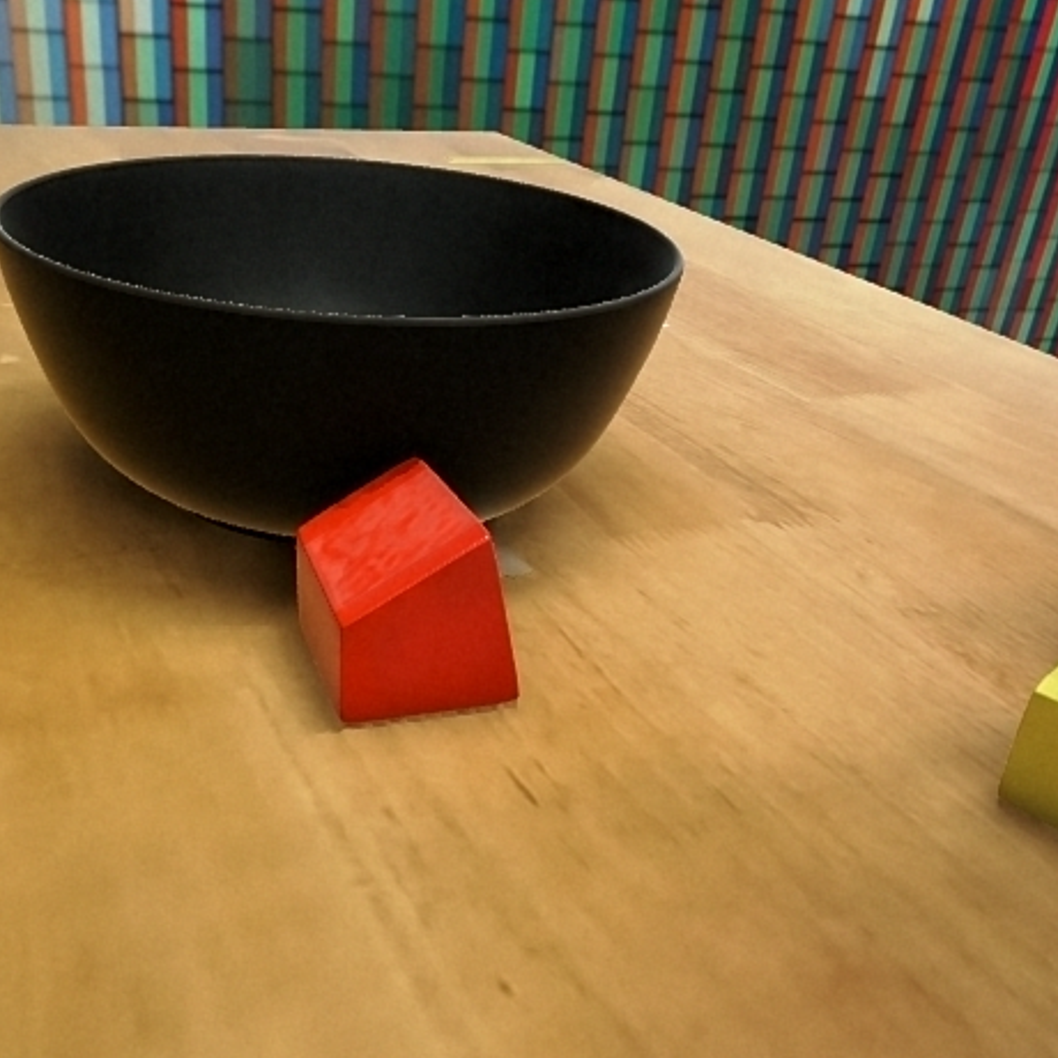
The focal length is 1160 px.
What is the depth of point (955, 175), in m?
1.18
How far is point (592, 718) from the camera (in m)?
0.23
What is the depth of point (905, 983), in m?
0.18
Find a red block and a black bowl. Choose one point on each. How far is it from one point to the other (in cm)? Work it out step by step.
Red block: at (435, 642), depth ≈ 21.9 cm
Black bowl: at (224, 401), depth ≈ 23.7 cm
Difference across the image ≈ 6.5 cm
Depth difference = 23.7 − 21.9 = 1.8 cm
Total distance = √(difference across the image² + depth difference²) = √(6.5² + 1.8²) = 6.7 cm
